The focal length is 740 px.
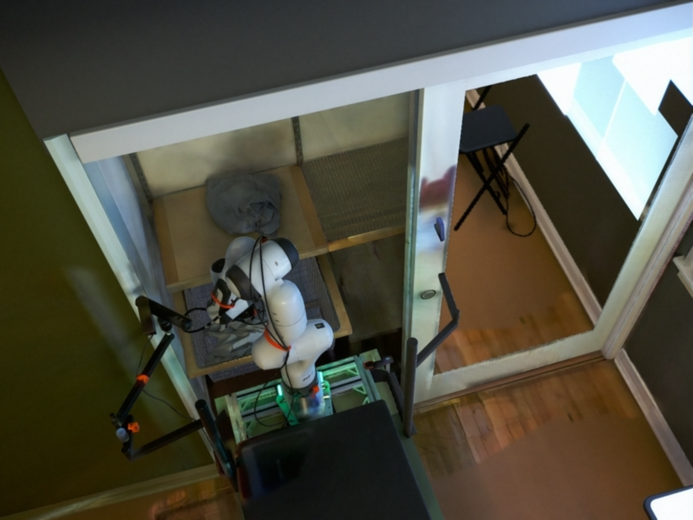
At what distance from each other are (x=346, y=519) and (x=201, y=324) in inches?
41.86

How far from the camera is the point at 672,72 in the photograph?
6.848ft

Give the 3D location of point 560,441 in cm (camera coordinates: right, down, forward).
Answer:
(96.3, 81.4, 334.4)

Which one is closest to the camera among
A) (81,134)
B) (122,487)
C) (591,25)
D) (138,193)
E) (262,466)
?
(81,134)

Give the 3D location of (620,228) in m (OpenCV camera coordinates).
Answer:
(0.997, -0.115, 2.704)

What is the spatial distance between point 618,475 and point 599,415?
28.2cm

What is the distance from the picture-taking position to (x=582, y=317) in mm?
3230

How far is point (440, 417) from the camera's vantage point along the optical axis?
11.259 ft

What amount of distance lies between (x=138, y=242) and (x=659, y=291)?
2086 millimetres

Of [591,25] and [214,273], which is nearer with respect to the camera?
[591,25]

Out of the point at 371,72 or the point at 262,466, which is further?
the point at 262,466

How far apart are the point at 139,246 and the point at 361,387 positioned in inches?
35.97

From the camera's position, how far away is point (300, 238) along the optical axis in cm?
277.0

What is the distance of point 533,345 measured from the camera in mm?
3319

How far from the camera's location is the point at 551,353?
344.2cm

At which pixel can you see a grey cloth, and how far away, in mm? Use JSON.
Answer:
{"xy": [259, 210], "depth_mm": 2692}

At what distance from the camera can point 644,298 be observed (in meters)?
3.132

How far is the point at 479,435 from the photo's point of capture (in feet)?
11.070
